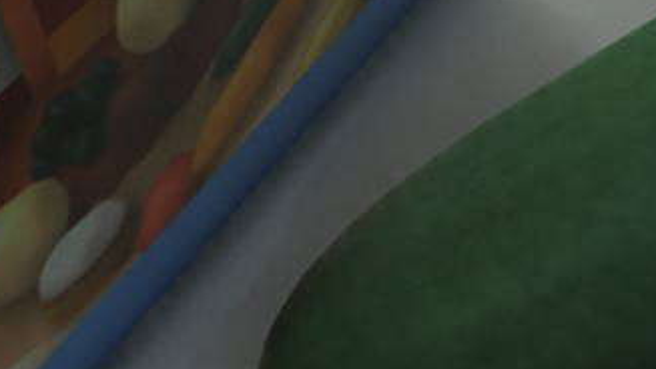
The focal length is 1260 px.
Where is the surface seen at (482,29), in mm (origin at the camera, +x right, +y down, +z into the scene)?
(25, -25, 210)

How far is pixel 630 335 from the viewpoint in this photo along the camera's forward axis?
4.25 inches

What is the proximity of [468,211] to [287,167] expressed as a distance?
0.073 meters

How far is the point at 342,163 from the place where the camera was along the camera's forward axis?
0.634 ft

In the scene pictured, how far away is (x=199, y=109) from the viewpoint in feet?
0.556

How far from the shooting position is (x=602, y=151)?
11.7 cm

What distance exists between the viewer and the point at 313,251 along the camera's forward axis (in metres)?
0.182

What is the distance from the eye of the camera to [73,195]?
0.152m

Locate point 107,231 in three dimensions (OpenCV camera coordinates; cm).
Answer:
(-2.9, 0.6, 16.1)

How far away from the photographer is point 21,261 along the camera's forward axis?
0.148 meters

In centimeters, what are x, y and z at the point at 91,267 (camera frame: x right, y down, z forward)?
(-3.1, 1.1, 16.1)

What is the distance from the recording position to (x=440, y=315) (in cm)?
11.7

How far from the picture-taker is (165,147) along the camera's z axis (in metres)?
0.166
